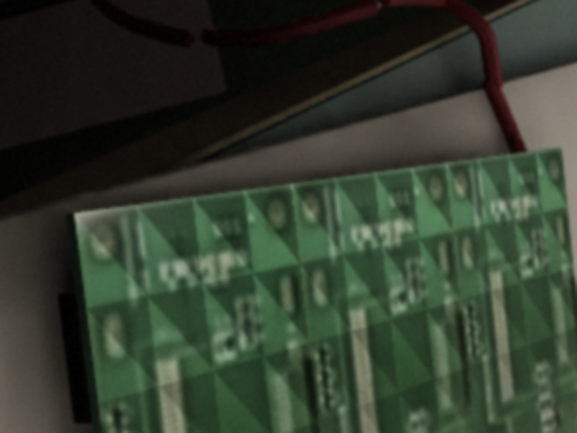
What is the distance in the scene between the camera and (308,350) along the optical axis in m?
0.210

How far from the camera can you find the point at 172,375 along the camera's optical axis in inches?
7.40

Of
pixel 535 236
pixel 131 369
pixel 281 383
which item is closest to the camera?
pixel 131 369

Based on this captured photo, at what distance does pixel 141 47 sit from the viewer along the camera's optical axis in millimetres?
1189

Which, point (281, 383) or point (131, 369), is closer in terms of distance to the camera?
point (131, 369)

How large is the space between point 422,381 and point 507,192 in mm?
45

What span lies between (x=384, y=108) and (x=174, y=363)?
89 millimetres

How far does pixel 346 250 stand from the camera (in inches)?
8.61

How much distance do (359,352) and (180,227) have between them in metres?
0.044

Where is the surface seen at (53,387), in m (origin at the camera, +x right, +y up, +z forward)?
(-0.032, -0.023, 0.189)

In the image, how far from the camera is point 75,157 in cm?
117.3

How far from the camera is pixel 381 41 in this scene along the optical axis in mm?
293

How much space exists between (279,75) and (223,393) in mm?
1197

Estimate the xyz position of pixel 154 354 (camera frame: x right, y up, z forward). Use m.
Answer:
(-0.018, -0.018, 0.186)

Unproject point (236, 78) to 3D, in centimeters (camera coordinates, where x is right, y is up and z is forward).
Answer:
(-4.9, 13.1, 133.2)

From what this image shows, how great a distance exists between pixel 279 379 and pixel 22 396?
3.9 cm

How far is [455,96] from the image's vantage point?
10.63 inches

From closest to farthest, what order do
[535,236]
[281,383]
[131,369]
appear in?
[131,369]
[281,383]
[535,236]

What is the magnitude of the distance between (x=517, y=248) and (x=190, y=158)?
0.072m

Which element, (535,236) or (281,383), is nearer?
(281,383)

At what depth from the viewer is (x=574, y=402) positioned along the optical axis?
0.273 metres

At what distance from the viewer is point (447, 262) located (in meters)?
0.241
